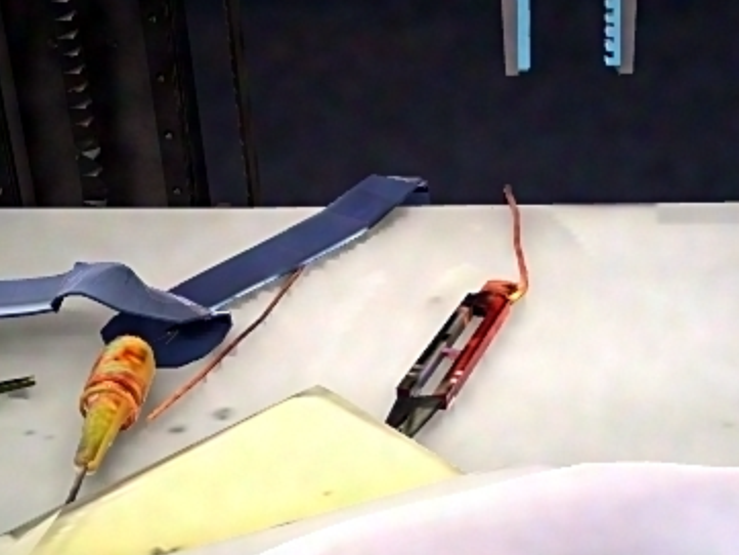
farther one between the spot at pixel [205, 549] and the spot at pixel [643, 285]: The spot at pixel [643, 285]
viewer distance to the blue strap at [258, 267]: 68.9 centimeters
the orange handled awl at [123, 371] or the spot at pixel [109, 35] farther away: The spot at pixel [109, 35]
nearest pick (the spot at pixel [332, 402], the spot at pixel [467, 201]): The spot at pixel [332, 402]
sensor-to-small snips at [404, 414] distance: 59.7 centimeters
